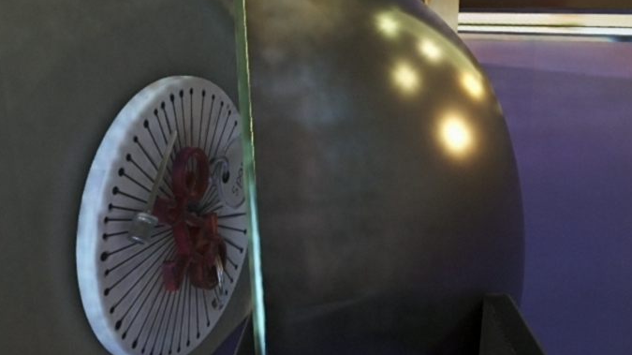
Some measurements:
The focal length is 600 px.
Comparing how far the spot at [154, 66] and the spot at [262, 315] are from the camera, the farther is the spot at [154, 66].
In this image, the depth of the silver metal bowl at [332, 90] is roughly 0.124 m.
The front-to-back separation from the spot at [267, 233] back to the spot at [628, 148] is 0.497 m.
Measured from the camera, the spot at [269, 129] is 0.117 m away.
The spot at [615, 60] is farther from the camera than the spot at [343, 22] by 1.118 m.
Straight-line distance, the spot at [615, 60] to the silver metal bowl at [332, 90]: 1.324 m.
The vector from the spot at [343, 22] to the spot at [262, 315] has a length of 0.067 m.
